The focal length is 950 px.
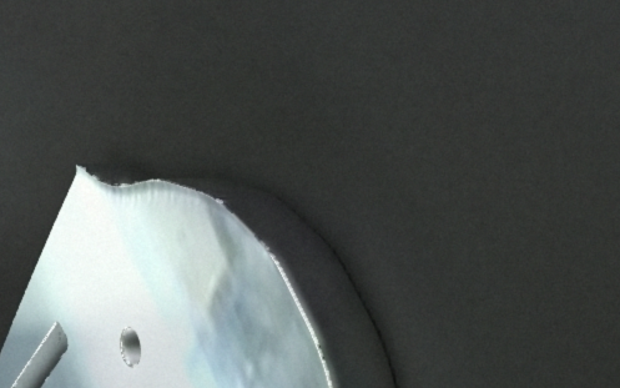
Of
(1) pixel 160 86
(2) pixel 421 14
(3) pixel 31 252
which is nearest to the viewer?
(2) pixel 421 14

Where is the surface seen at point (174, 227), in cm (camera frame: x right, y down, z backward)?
(-3.5, 0.9, -24.9)

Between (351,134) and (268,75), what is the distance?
0.035 m

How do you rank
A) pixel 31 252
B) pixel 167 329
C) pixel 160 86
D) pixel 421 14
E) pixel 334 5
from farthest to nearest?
pixel 31 252, pixel 160 86, pixel 167 329, pixel 334 5, pixel 421 14

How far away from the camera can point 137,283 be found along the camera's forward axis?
10.36 inches

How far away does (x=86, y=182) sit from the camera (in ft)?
0.932

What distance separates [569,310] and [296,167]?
0.084 meters

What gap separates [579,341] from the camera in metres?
0.180

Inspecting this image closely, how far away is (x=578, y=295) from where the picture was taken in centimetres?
18.0

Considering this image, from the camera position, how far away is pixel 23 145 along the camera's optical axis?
362mm

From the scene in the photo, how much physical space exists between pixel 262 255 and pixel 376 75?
49mm

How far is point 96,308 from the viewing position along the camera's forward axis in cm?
28.1

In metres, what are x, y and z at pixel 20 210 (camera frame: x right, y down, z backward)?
(-0.111, 0.006, -0.365)

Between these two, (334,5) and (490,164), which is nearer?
(490,164)

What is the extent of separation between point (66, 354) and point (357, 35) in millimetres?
143

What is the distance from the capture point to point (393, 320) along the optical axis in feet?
0.710

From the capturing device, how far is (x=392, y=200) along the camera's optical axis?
21.5cm

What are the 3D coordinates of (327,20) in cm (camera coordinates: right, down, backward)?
(0.4, -4.2, -23.0)

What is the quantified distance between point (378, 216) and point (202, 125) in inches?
2.91

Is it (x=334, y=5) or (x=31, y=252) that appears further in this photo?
(x=31, y=252)

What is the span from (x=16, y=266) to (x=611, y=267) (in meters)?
0.257

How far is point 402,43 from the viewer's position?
21.1 centimetres

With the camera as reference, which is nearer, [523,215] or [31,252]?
[523,215]
